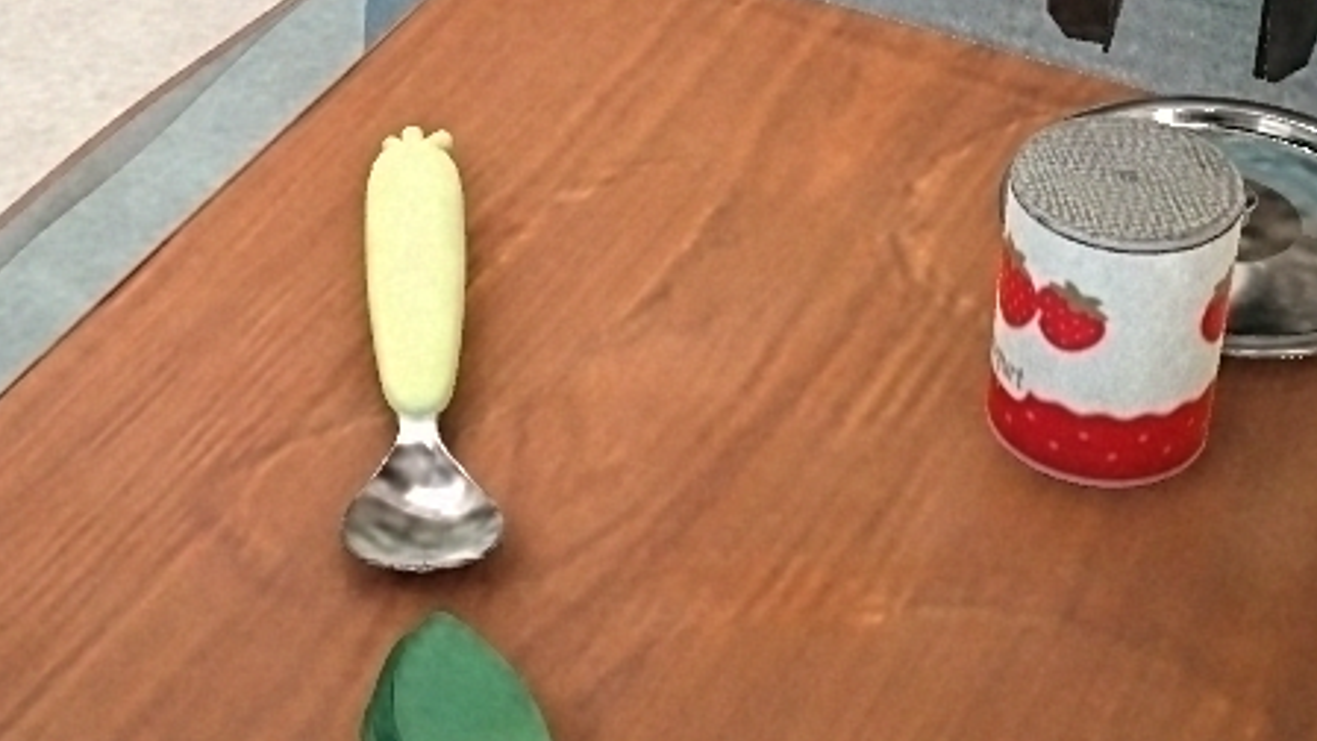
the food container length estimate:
7.4 centimeters
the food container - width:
4.3 centimeters
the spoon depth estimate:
62.0 centimeters
